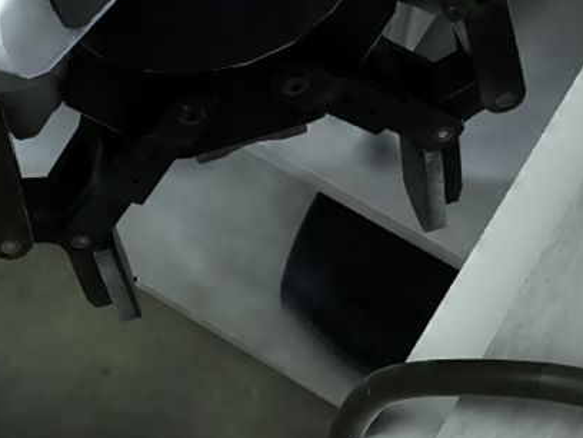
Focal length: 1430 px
camera depth of point [76, 388]: 1.27 m
camera depth of point [192, 163]: 1.24 m
camera depth of point [246, 169]: 1.24 m
camera depth of point [3, 19]: 0.23 m
camera depth of point [449, 344]: 0.38 m
